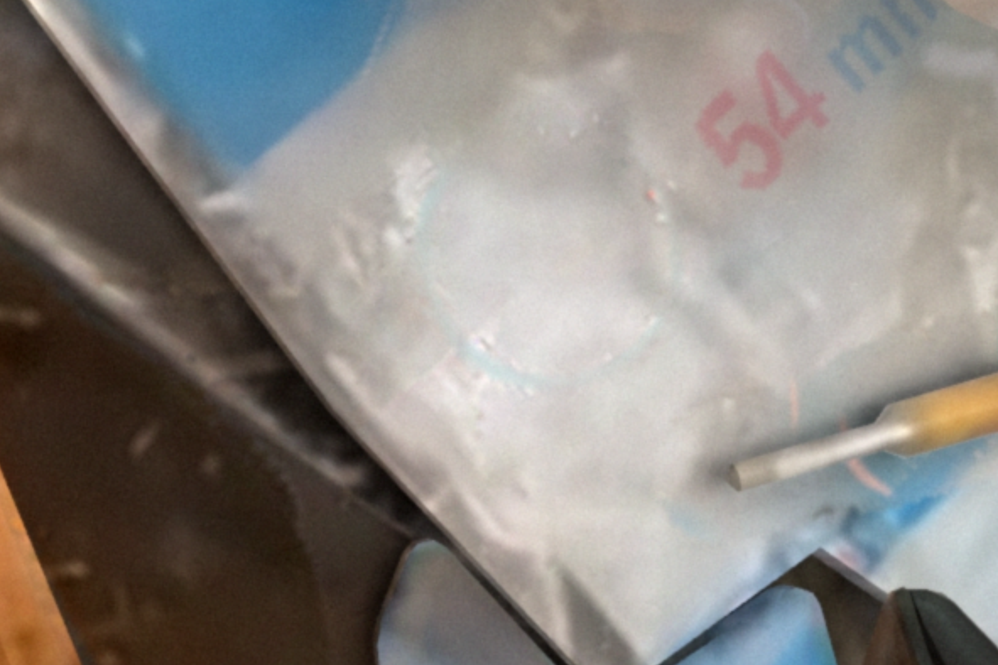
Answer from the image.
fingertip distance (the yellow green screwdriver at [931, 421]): 21cm
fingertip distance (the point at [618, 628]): 19cm
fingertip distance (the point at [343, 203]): 19cm
